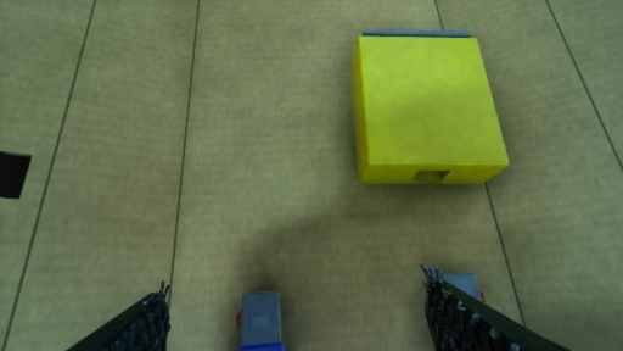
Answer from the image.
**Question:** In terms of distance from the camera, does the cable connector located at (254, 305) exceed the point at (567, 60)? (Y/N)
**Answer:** N.

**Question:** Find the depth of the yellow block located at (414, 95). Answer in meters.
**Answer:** About 0.153 meters from the camera.

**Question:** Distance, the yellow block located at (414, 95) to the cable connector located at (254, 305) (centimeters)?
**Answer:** It comes to 11.4 centimeters.

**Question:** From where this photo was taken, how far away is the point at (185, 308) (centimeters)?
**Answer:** It's 13.7 centimeters away.

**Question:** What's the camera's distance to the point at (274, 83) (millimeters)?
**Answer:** Depth: 182 millimeters.

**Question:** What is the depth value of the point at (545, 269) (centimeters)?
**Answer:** It's 14.3 centimeters away.

